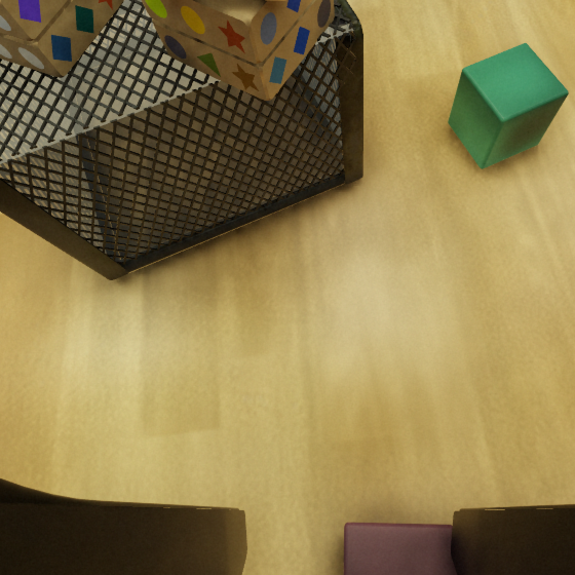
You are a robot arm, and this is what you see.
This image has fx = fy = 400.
> What translation, sideways and vertical only, points the jaws at the green cube at (511,98) in mm?
55 mm right, then 104 mm up.
> How far must I translate sideways so my jaws align with point (220,119) in mm?
33 mm left.
> pointing line of jaws within 35 mm of point (166,283)
No.
> How far left/right, up/down and in/out from the fingertips is point (154,21) in mm?
43 mm left, then 110 mm up, then 25 mm forward.
> how far forward along the gripper's axis is the green cube at (511,98) relative to the finger tips
Report lengths in mm.
68 mm.
> What vertical offset, in the gripper frame, lies between point (220,119) and the gripper's approach axis in mm?
92 mm up.
> Along the line the hand is pointing, how far ahead of the fingertips does point (220,119) lie in mm?
37 mm.
